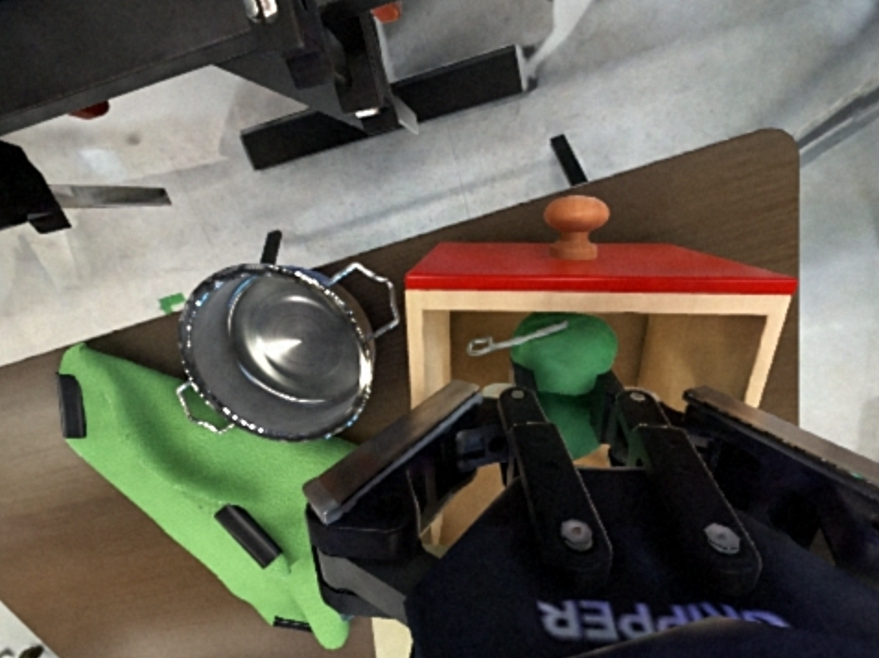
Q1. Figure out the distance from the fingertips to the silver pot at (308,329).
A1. About 14.1 cm from the silver pot.

